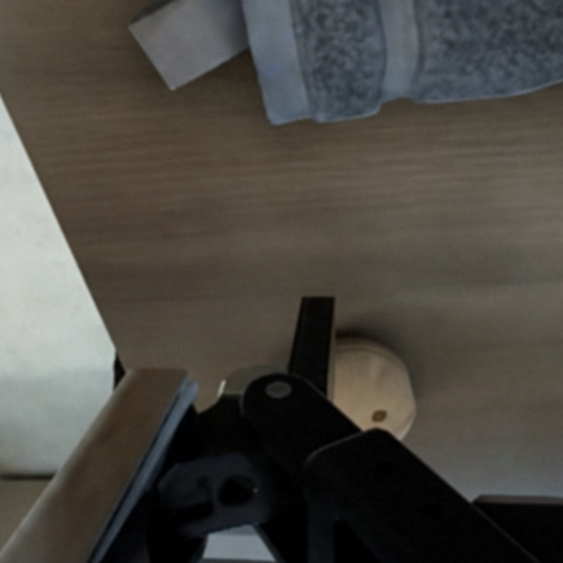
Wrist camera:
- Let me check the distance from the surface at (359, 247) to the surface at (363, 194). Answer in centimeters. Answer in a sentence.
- Measured point to point, the surface at (359, 247) and the surface at (363, 194) are 2.2 centimeters apart.
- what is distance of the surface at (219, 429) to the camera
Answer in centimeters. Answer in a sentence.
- The camera is separated from the surface at (219, 429) by 11.5 centimeters.
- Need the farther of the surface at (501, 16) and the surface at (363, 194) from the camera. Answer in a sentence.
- Of the surface at (501, 16) and the surface at (363, 194), the one sitting further away is the surface at (363, 194).
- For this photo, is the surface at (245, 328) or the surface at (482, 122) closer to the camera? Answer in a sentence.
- Of the surface at (245, 328) and the surface at (482, 122), the one in front from the camera's view is the surface at (482, 122).
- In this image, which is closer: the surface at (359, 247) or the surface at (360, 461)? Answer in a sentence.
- Measured from the camera, the closer of the surface at (359, 247) and the surface at (360, 461) is the surface at (360, 461).
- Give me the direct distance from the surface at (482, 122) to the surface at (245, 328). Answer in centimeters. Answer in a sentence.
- From the surface at (482, 122) to the surface at (245, 328) it is 11.7 centimeters.
